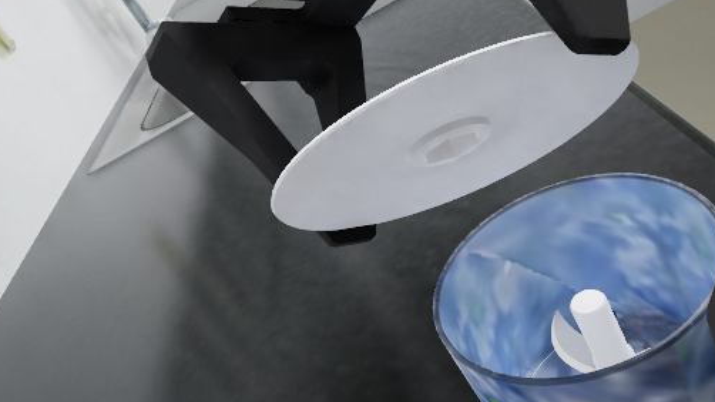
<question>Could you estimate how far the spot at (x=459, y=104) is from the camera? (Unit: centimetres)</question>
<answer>13.8 cm</answer>
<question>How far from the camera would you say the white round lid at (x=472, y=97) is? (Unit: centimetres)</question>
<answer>13.7 cm</answer>
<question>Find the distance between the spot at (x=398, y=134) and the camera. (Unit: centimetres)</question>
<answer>14.1 cm</answer>
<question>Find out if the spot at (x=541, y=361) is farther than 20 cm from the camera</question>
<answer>Yes</answer>
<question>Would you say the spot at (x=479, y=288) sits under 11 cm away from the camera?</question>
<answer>No</answer>
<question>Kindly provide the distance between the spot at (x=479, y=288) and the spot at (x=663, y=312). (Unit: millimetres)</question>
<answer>72 mm</answer>
